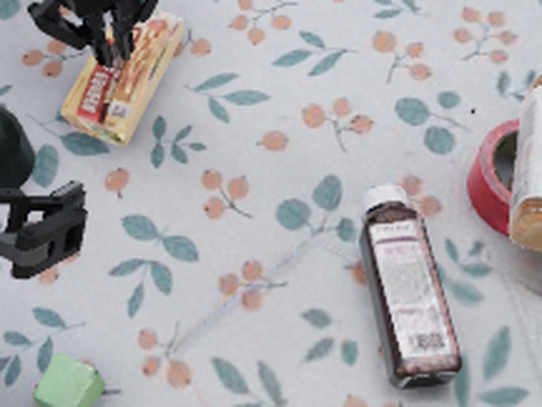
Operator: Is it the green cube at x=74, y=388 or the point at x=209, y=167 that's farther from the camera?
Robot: The point at x=209, y=167.
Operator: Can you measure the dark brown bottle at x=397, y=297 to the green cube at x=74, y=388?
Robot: Approx. 255 millimetres.
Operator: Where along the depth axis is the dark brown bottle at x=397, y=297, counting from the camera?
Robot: Approx. 596 millimetres.
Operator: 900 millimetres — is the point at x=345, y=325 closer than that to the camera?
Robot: Yes.
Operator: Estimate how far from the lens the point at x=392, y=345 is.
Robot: Approx. 584 millimetres.
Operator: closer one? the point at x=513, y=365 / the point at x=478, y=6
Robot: The point at x=513, y=365.
